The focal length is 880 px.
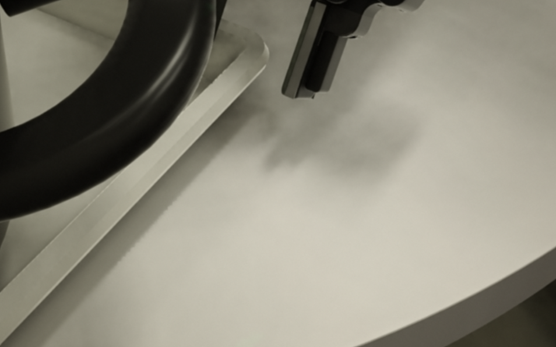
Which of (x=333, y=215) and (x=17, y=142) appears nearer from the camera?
(x=17, y=142)

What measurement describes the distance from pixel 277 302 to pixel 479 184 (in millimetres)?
100

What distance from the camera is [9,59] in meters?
0.377

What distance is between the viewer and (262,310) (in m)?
0.295

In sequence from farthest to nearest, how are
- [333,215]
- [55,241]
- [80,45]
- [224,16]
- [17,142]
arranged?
[224,16], [80,45], [333,215], [55,241], [17,142]

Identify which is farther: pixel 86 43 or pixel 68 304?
pixel 86 43

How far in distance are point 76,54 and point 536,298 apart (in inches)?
36.75

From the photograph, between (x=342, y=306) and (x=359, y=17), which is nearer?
(x=342, y=306)

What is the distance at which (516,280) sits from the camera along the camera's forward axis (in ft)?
1.047

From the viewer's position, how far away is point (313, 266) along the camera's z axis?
1.017ft

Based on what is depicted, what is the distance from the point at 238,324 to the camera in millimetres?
291

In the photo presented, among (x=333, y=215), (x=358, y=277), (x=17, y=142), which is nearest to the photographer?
(x=17, y=142)

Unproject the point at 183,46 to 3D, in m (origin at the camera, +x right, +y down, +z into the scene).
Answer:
(-0.022, -0.029, 0.204)

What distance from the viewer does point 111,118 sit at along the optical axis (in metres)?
0.193

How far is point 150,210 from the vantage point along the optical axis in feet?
1.067

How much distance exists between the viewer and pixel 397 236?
1.056 feet

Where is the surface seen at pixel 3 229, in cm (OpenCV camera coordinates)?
(-8.1, 1.6, 25.8)

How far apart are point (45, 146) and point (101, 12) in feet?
0.673

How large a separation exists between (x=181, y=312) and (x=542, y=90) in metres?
0.196

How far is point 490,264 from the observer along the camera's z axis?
1.031ft

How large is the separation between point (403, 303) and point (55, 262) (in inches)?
4.60

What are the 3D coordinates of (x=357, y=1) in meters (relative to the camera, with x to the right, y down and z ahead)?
(0.029, -0.063, 0.319)

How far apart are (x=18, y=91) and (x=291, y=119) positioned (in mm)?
112
